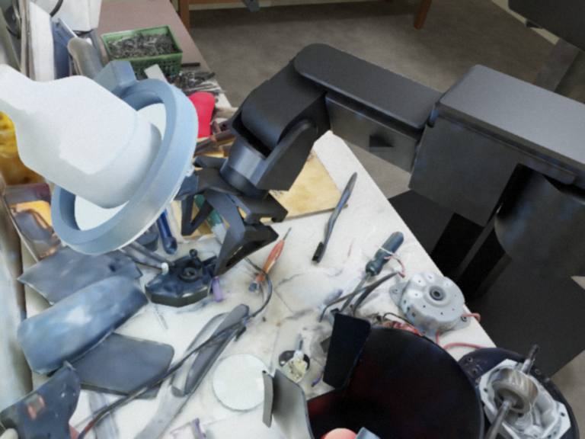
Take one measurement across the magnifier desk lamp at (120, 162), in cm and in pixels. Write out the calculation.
True size ≈ 25.3 cm
Edges: (69, 40), (156, 249)
Apparent size = √((156 - 69)² + (249 - 40)²) = 226 px
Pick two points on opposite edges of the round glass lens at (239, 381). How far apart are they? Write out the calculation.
True size ≈ 5.8 cm
Edges: (235, 409), (244, 354)
Apparent size = √((244 - 235)² + (409 - 354)²) = 56 px
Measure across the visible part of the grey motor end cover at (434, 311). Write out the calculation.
True size ≈ 7.8 cm
Edges: (416, 273), (444, 332)
Apparent size = √((444 - 416)² + (332 - 273)²) = 65 px
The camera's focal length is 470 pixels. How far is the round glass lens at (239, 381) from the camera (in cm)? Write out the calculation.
Depth = focal length × true size / apparent size = 470 × 5.8 / 56 = 48.7 cm
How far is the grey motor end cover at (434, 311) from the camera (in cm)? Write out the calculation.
Depth = focal length × true size / apparent size = 470 × 7.8 / 65 = 56.4 cm
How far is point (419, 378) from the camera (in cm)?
42.7
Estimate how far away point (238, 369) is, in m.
0.500
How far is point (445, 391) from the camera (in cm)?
40.3
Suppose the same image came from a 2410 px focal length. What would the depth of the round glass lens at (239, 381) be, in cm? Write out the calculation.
Depth = focal length × true size / apparent size = 2410 × 5.8 / 56 = 249.6 cm
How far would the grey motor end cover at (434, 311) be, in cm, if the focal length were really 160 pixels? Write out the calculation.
Depth = focal length × true size / apparent size = 160 × 7.8 / 65 = 19.2 cm
